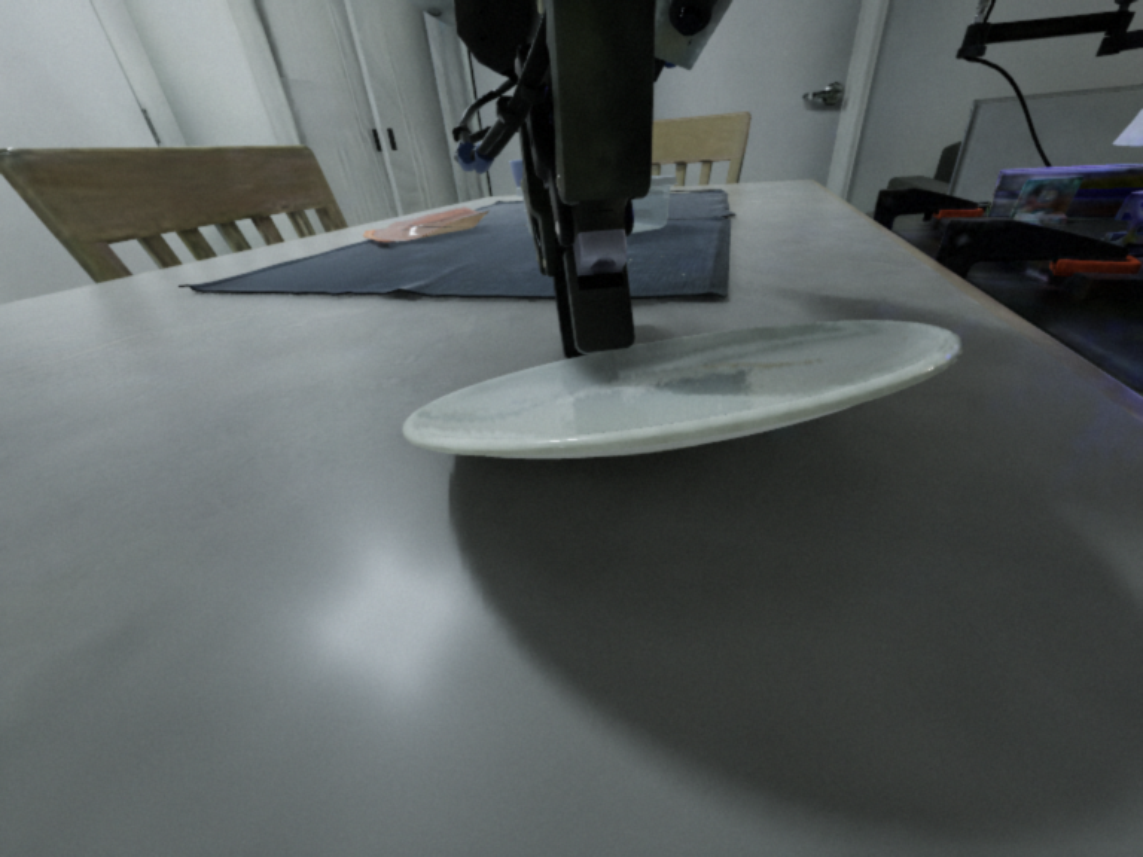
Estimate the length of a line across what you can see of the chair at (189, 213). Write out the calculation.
Actual size ≈ 40.5 cm
Edge pixels: (37, 215), (340, 212)
Apparent size = √((340 − 37)² + (215 − 212)²) = 303 px
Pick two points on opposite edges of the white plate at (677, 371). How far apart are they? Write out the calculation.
Actual size ≈ 10.7 cm
Edge pixels: (404, 438), (962, 345)
Apparent size = √((962 − 404)² + (438 − 345)²) = 566 px
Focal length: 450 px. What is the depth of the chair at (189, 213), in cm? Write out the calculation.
Distance = focal length × actual size / apparent size = 450 × 40.5 / 303 = 60.1 cm
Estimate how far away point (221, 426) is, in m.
0.17
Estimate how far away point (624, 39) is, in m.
0.12
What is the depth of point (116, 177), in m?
0.53
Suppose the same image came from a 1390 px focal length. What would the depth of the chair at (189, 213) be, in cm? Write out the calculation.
Distance = focal length × actual size / apparent size = 1390 × 40.5 / 303 = 185.8 cm
